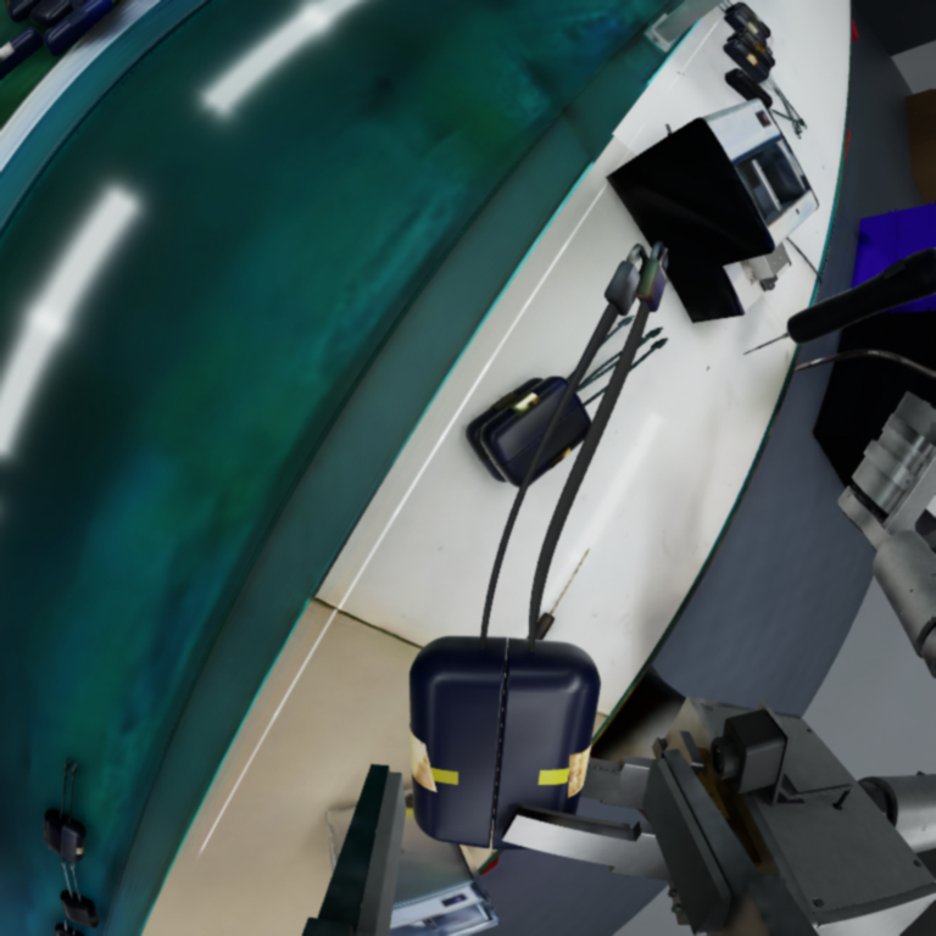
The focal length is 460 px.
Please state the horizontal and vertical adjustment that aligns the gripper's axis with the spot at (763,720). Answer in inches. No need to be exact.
4 inches right, then 1 inch down.
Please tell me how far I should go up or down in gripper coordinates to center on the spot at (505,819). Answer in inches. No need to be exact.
2 inches down.
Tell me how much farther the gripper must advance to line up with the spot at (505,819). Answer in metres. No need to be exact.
Around 0.03 metres.
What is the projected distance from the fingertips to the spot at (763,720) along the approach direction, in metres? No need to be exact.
Around 0.04 metres.
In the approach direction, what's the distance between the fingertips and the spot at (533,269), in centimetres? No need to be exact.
Around 35 centimetres.
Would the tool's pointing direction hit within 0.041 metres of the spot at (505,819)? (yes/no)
No.
